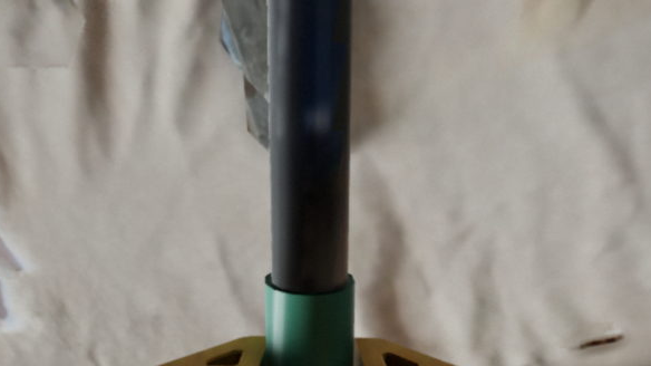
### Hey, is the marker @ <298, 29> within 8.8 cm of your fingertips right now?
yes

